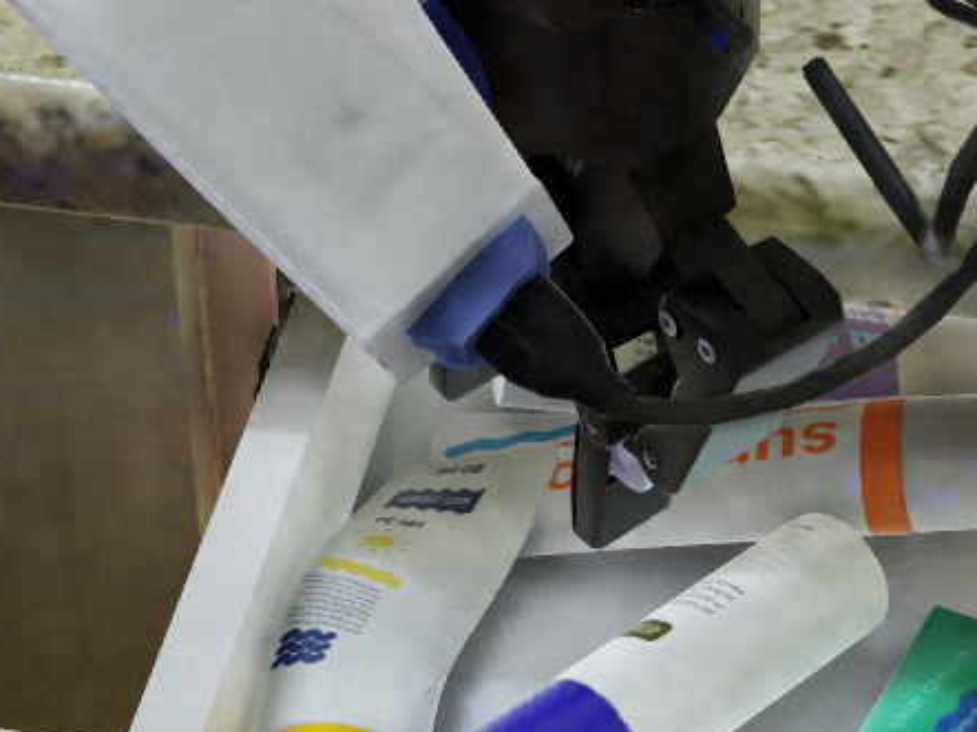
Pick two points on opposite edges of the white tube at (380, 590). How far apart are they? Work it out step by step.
True size ≈ 4.3 cm
Edges: (309, 559), (472, 631)
Apparent size = √((472 - 309)² + (631 - 559)²) = 178 px
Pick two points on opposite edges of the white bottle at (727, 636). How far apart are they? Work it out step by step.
True size ≈ 3.3 cm
Edges: (691, 587), (774, 700)
Apparent size = √((774 - 691)² + (700 - 587)²) = 140 px
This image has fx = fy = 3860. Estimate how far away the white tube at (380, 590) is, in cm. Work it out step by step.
Distance = focal length × true size / apparent size = 3860 × 4.3 / 178 = 93.2 cm
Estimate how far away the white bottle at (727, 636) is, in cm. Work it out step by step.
Distance = focal length × true size / apparent size = 3860 × 3.3 / 140 = 91.0 cm
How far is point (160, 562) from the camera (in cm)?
102.8
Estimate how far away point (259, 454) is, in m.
0.909
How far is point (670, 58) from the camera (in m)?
0.678
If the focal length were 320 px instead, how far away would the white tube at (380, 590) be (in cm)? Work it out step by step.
Distance = focal length × true size / apparent size = 320 × 4.3 / 178 = 7.7 cm
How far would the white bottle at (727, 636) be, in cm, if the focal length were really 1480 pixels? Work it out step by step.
Distance = focal length × true size / apparent size = 1480 × 3.3 / 140 = 34.9 cm
